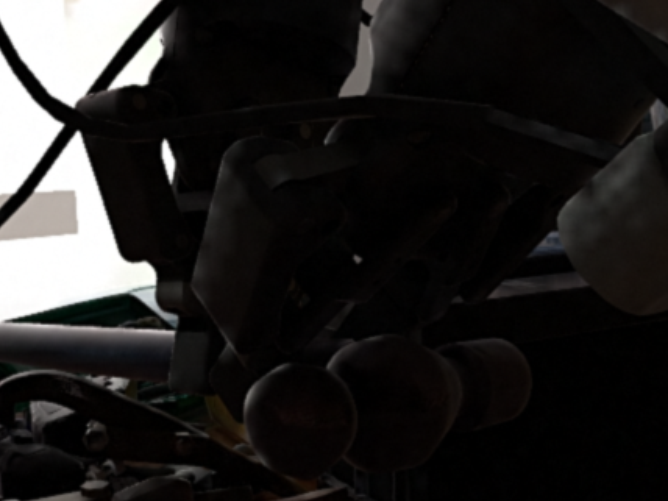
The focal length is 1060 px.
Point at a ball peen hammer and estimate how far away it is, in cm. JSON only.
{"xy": [372, 425], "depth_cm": 31.1}
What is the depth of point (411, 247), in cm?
29.5
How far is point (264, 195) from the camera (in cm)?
25.5
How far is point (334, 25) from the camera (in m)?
0.377
